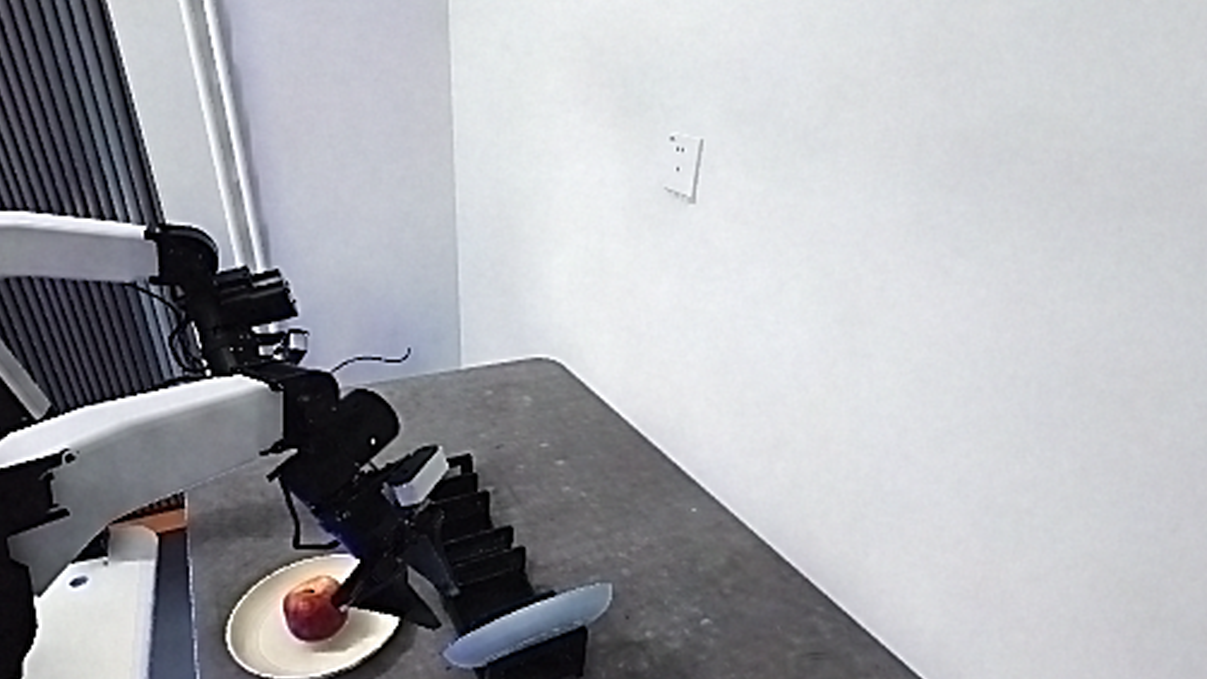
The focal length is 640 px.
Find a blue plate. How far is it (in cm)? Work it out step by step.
Pixel: (502, 644)
Edges: (447, 659), (611, 593)
Span in the image = sqrt((611 - 447)**2 + (659 - 593)**2) = 177 px
Real span ~ 18.2 cm
Depth = focal length * real span / span in the image = 640 * 18.2 / 177 = 65.8 cm
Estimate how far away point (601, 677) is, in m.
0.761
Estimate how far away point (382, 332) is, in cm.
199.0
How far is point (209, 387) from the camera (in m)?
0.449
